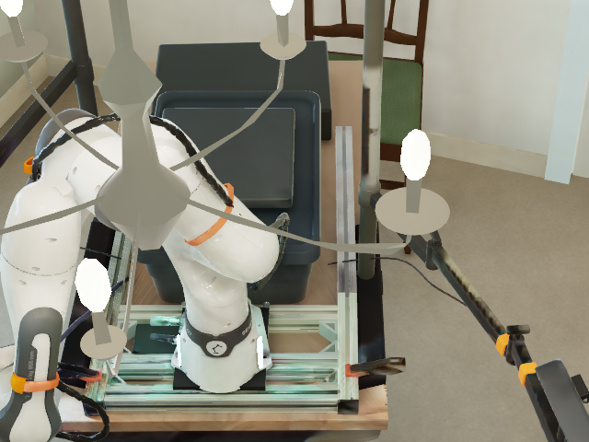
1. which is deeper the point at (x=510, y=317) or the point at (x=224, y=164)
point at (x=510, y=317)
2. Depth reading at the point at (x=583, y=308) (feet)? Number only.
11.3
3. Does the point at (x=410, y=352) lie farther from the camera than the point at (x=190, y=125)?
Yes
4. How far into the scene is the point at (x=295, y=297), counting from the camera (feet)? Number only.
7.7
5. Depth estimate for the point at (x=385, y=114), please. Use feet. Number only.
11.2
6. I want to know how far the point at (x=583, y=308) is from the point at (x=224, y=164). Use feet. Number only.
5.0
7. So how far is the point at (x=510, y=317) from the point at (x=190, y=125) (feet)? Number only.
4.5
